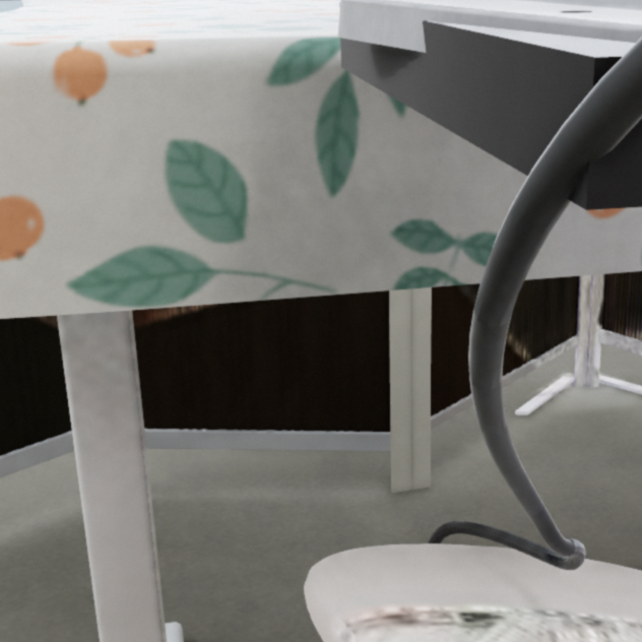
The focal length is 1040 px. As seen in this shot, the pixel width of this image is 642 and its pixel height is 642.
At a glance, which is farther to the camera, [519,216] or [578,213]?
[578,213]

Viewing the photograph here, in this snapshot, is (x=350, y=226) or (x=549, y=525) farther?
(x=350, y=226)

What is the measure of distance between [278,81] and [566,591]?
29.2cm

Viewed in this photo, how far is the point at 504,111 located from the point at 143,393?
1.429 m

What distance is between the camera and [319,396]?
154.3cm

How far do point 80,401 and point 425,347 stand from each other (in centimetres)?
80.6

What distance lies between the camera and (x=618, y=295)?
186.2 centimetres

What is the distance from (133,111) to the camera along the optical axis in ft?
1.345

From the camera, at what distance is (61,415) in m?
1.530

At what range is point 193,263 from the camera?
431mm

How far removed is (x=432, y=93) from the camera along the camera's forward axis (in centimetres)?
20.9

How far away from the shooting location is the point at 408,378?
60.01 inches

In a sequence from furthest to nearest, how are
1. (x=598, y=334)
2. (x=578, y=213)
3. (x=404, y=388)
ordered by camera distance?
(x=598, y=334) > (x=404, y=388) > (x=578, y=213)

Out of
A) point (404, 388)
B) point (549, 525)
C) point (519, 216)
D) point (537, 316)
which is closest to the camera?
point (519, 216)

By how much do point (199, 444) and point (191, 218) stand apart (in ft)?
3.847

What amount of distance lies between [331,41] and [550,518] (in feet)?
0.673

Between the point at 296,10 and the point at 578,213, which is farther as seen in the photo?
the point at 296,10

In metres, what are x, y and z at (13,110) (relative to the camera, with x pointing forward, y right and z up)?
(0.404, -0.115, 0.079)

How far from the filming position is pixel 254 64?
412 millimetres

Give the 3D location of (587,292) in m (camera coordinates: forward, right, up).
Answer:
(1.885, 0.489, 0.054)

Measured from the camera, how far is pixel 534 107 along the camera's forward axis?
0.488 feet

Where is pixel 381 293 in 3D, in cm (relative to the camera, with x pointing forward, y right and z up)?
(148.6, 8.7, 4.0)

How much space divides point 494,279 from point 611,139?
0.041 m
